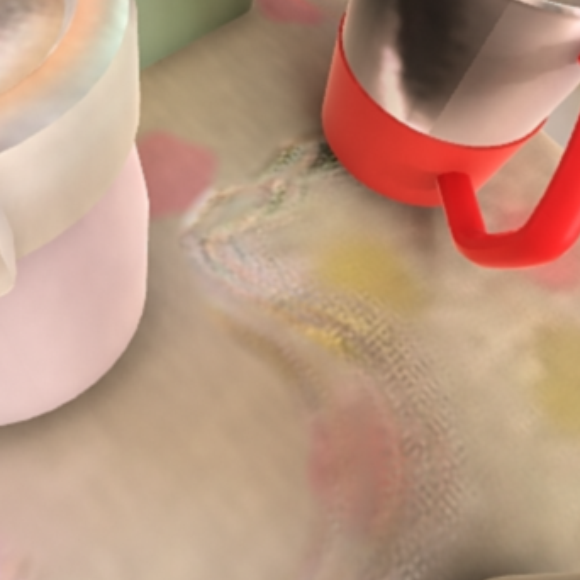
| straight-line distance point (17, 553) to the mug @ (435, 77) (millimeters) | 134 |
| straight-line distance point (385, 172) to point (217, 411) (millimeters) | 80 |
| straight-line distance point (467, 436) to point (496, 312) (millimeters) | 38 |
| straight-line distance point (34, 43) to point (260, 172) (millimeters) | 110 |
